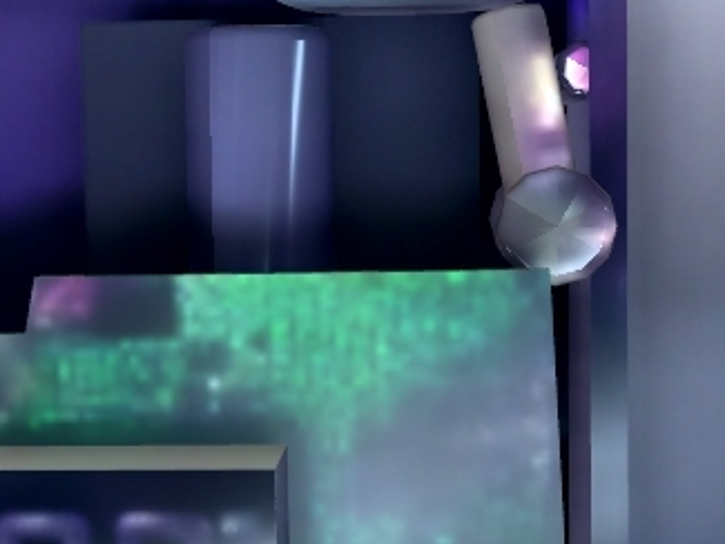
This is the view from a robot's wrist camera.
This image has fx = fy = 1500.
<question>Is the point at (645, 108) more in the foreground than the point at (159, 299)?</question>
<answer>Nope.</answer>
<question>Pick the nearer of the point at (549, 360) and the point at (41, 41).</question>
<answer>point at (549, 360)</answer>
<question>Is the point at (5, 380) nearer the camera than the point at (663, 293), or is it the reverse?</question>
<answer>point at (5, 380)</answer>
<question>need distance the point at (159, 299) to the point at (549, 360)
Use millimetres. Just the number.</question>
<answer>34</answer>
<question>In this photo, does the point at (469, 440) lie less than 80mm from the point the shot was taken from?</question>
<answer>Nope.</answer>
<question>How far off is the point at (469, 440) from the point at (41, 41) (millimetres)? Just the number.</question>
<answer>71</answer>
